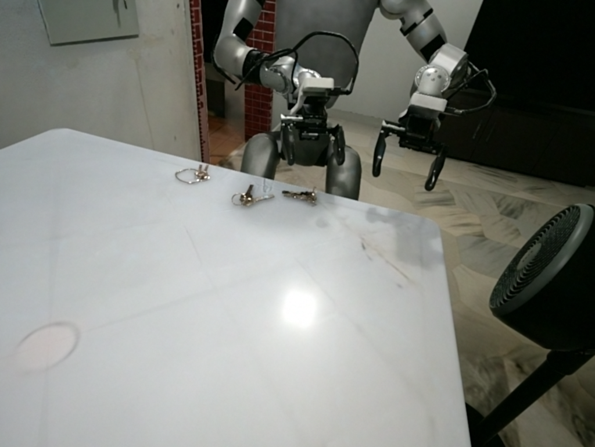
Q1. Find the distance between the surface at (58, 7) and the camera. Report lengths in cm. Answer in a sentence.
A1. The distance from the camera to the surface at (58, 7) is 71.7 centimetres.

Q2. Which one is more distant from the lens: the surface at (56, 62) or the keys seen at (295, 194)? Answer in a sentence.
A2. Between the surface at (56, 62) and the keys seen at (295, 194), the greater distance from the camera belongs to the surface at (56, 62).

Q3. Which is the more distant of the surface at (275, 249) and the surface at (278, 208)? Answer in a sentence.
A3. Checking the surface at (275, 249) against the surface at (278, 208), the farther from the camera turns out to be the surface at (278, 208).

Q4. Estimate depth: the surface at (293, 287). Report lengths in cm. Answer in a sentence.
A4. Along the camera's viewing axis, the surface at (293, 287) is 39.0 centimetres out.

Q5. Distance between the keys seen at (295, 194) and the surface at (594, 323) please
Report lengths in cm. Answer in a sentence.
A5. The surface at (594, 323) lies at a distance from the keys seen at (295, 194) of about 47.4 centimetres.

Q6. Estimate the real-world distance between the surface at (293, 287) and the surface at (154, 207). Report lengths in cm. Answer in a sentence.
A6. A string stretched from the surface at (293, 287) to the surface at (154, 207) would measure 25.7 centimetres.

Q7. Is the gap between the camera and the surface at (154, 207) smaller than 30 centimetres? Yes or no?
A7. No.

Q8. Taking 30 centimetres as the threshold, is the surface at (594, 323) beyond it from the camera? Yes or no?
A8. Yes.

